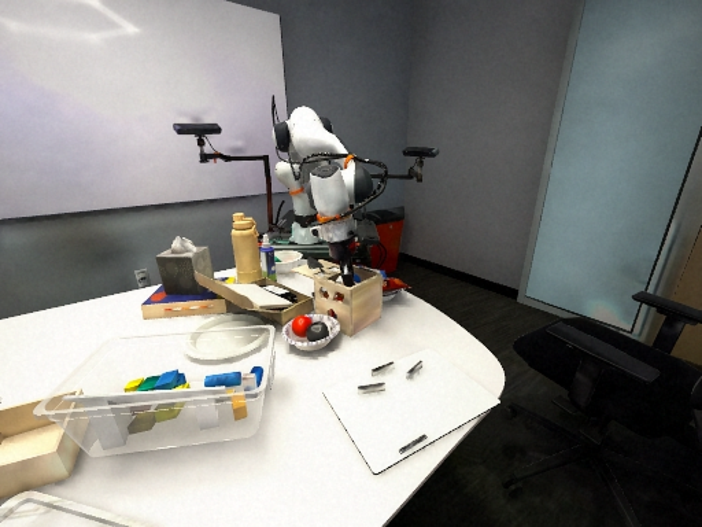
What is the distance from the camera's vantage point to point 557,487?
47.68 inches

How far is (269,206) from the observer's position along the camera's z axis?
1678mm

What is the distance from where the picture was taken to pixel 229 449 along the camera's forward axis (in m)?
0.525

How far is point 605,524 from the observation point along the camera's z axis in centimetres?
109.1

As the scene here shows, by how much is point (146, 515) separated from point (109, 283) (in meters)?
1.997

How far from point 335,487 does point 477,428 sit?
1.266m

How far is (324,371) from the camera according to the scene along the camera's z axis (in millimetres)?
709

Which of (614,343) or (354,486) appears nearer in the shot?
(354,486)

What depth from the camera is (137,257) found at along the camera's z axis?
2.026 m

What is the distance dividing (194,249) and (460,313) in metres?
2.094

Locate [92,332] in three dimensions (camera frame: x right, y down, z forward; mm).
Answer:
(-726, 194, 866)

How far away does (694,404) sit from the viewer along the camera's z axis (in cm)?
80.5

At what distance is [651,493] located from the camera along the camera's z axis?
118.9 centimetres

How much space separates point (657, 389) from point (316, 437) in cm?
109.9

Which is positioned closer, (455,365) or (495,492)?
(455,365)

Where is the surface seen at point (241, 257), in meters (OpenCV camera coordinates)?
(-0.400, -0.023, 1.131)
